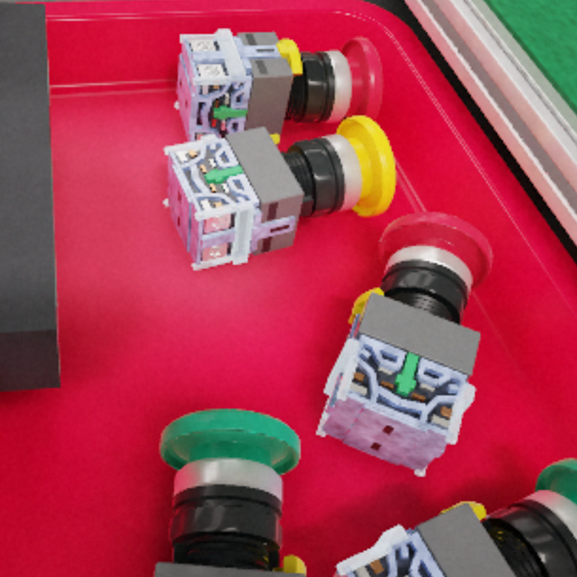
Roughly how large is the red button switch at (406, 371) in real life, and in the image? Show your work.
Physical size ≈ 8.3 cm
Endpoints: (376, 457), (460, 219)
Size in pixels = sqrt((460 - 376)^2 + (457 - 219)^2) = 252 px
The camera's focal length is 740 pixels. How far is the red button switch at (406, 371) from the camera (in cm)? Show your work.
Depth = focal length * physical size / size in pixels = 740 * 8.3 / 252 = 24.4 cm
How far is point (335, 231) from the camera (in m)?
0.293
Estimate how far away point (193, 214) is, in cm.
25.5
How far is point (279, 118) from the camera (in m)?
0.303
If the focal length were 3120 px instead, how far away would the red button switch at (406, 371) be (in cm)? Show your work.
Depth = focal length * physical size / size in pixels = 3120 * 8.3 / 252 = 102.8 cm
